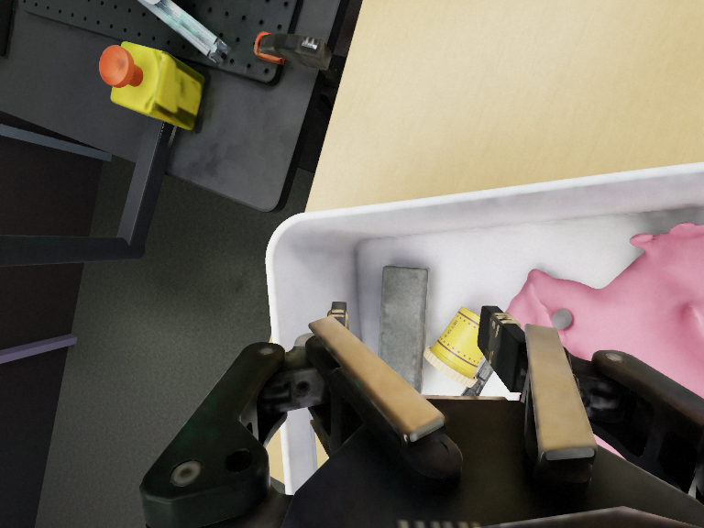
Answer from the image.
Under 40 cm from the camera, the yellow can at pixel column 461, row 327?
yes

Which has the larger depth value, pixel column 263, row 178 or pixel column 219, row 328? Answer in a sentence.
Pixel column 219, row 328 is the more distant one.

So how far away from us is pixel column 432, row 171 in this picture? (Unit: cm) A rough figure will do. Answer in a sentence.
The camera is 33 cm from pixel column 432, row 171.

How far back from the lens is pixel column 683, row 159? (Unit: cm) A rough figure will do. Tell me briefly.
28 cm.

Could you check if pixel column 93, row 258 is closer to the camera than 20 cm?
no

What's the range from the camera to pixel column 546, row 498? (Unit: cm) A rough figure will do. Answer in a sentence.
Pixel column 546, row 498 sits about 7 cm away.

